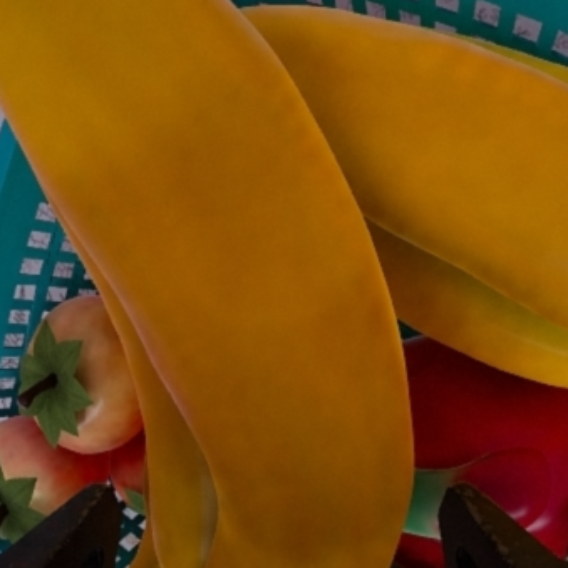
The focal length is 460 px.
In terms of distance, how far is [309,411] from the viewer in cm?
5.7

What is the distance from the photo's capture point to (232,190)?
0.047 m

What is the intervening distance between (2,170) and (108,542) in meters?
0.113

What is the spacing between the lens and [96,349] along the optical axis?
136mm

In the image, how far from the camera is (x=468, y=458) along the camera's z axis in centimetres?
10.1

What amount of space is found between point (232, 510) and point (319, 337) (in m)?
0.042

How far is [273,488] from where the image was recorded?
6.2cm

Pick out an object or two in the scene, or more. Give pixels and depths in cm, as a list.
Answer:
- teal plastic basket (563,4): 7.1 cm

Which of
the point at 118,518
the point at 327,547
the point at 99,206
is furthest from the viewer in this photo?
the point at 118,518

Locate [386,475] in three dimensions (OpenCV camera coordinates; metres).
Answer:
(0.016, 0.030, 0.066)

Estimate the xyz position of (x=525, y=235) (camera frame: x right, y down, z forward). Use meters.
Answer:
(0.032, -0.006, 0.054)

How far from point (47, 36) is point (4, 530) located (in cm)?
17.2

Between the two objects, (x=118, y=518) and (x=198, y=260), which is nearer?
(x=198, y=260)

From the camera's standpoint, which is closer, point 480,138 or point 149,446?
point 480,138

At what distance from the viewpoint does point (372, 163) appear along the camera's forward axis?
0.065 m

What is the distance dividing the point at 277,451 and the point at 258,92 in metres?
0.046

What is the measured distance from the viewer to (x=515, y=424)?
0.099m

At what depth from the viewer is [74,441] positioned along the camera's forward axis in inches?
5.43
